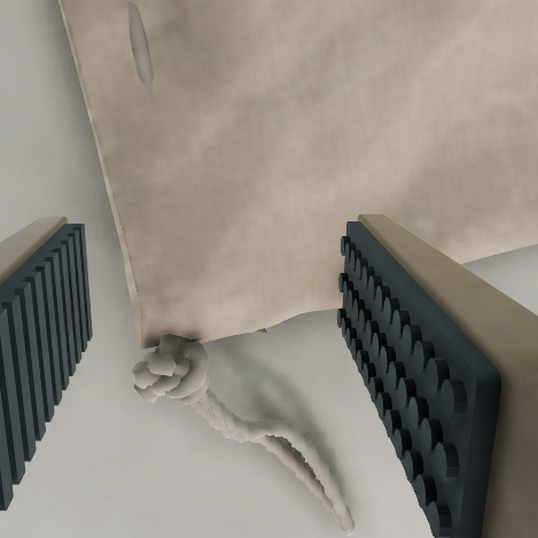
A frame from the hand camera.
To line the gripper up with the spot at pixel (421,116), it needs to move 1.8 inches to the right.
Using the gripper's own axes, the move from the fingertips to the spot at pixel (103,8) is 0.8 inches to the left, 1.7 inches up and 1.0 inches forward.
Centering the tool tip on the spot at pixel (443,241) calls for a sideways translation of 2.1 inches to the right.
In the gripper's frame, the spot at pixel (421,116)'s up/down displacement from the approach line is 0.9 inches up.
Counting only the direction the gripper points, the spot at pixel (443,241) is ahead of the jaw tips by 1.8 inches.
